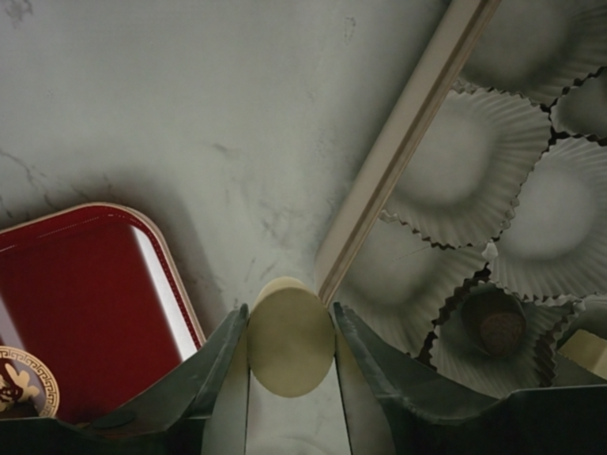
Estimate depth: the spot at [360, 131].
Answer: Around 0.228m
The white square chocolate at [596, 347] and the beige box at [438, 69]: which is further from the camera?
Answer: The white square chocolate
Do you think the spot at [448, 413] or the spot at [247, 75] is closer to the camera?
Answer: The spot at [448, 413]
From this vantage point, how far off is the dark brown chocolate at [493, 317]?
Answer: Around 0.231m
How far do you reckon the spot at [360, 131] is from the dark brown chocolate at [493, 317]?
Answer: Around 0.112m
Checking: how far is the spot at [153, 283] from my camera right now?
Answer: Around 0.244m
